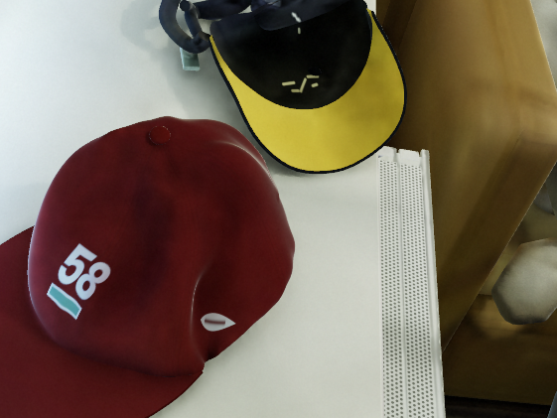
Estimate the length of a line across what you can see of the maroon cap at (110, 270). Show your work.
Physical size ≈ 16.6 cm
Endpoints: (42, 200), (203, 367)
Size in pixels = √((203 − 42)² + (367 − 200)²) = 232 px
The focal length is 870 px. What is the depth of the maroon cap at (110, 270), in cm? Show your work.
Depth = focal length × physical size / size in pixels = 870 × 16.6 / 232 = 62.3 cm
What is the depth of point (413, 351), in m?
0.903
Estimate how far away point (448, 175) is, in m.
1.314
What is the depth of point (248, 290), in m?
0.647
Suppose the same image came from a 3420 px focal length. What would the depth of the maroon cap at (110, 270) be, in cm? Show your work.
Depth = focal length × physical size / size in pixels = 3420 × 16.6 / 232 = 244.7 cm
